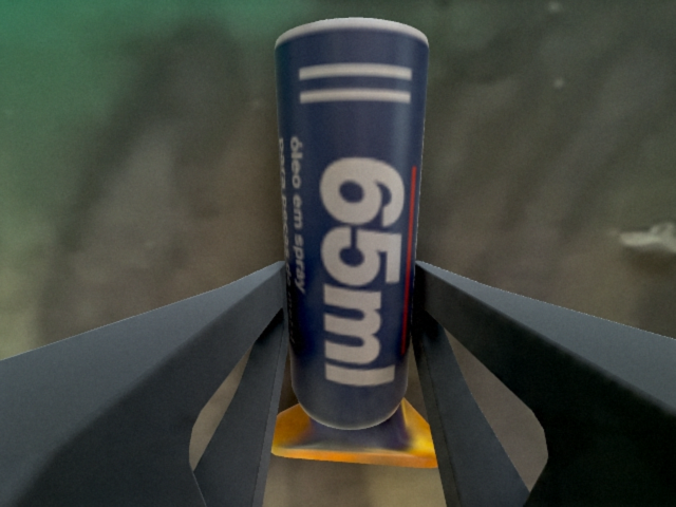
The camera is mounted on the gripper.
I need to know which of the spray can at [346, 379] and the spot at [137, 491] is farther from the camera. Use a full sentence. Between the spray can at [346, 379] and the spot at [137, 491], the one lying at greater depth is the spray can at [346, 379].
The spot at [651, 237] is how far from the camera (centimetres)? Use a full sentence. The estimated depth of the spot at [651, 237] from the camera is 10.6 cm.
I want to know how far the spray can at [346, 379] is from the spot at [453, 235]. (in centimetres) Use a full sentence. The direct distance between the spray can at [346, 379] and the spot at [453, 235] works out to 5.9 cm.
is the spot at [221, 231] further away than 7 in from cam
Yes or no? No.
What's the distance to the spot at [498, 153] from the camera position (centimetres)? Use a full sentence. The spot at [498, 153] appears at a camera distance of 10.0 cm.
